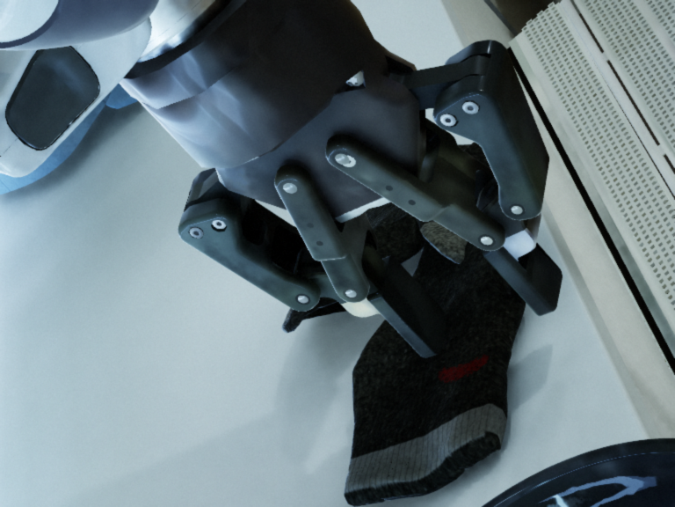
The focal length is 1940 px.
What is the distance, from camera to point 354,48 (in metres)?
0.63

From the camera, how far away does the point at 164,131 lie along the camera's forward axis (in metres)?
1.06

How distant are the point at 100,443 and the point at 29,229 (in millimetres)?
240

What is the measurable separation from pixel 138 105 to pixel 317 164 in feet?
1.53

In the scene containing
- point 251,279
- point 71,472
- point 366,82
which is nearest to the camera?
point 366,82

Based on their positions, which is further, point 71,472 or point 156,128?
point 156,128

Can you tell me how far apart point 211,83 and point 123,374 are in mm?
335

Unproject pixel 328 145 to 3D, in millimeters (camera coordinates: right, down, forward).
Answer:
(-3, -36, 646)

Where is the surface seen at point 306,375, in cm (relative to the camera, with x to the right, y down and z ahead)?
(-1.3, 5.1, 81.4)

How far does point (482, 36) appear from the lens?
3.944 feet

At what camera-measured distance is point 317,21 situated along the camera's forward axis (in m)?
0.62

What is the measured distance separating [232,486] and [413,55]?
247 millimetres

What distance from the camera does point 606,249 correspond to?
1025mm

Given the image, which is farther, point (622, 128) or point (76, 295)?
point (622, 128)

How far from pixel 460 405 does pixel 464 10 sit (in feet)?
1.80

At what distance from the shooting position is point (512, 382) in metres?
0.72

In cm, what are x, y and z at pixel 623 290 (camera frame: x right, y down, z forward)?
(14.4, 1.9, 97.8)

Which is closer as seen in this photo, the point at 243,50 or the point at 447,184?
the point at 243,50

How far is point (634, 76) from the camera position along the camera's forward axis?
1.11 meters

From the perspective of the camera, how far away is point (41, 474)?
907 mm

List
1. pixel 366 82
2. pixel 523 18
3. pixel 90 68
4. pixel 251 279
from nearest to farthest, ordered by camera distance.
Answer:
pixel 90 68 → pixel 366 82 → pixel 251 279 → pixel 523 18

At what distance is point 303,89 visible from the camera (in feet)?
2.02

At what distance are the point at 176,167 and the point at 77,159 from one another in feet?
0.37
